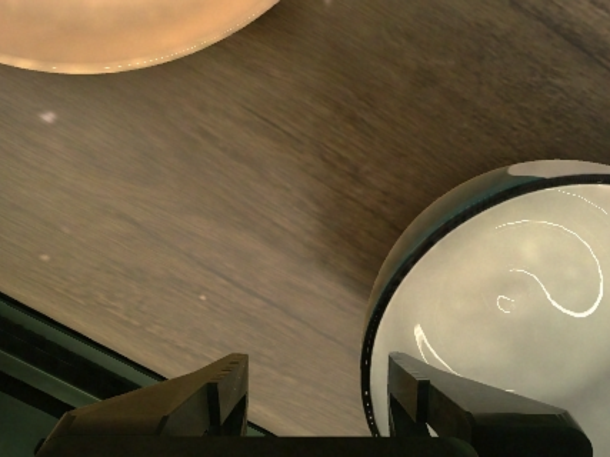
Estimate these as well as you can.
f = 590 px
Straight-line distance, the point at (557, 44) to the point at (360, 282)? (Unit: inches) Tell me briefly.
I get 4.3 inches.
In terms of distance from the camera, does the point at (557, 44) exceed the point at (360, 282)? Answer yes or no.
No
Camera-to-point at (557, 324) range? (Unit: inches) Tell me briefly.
It's 8.5 inches away.
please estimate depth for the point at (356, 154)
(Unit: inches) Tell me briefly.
It's roughly 8.4 inches from the lens.
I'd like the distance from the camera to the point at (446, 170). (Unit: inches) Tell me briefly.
It's 8.4 inches away.
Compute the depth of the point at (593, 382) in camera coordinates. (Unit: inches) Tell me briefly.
Estimated at 8.5 inches.
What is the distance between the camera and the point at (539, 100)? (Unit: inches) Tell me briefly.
8.0 inches or so.
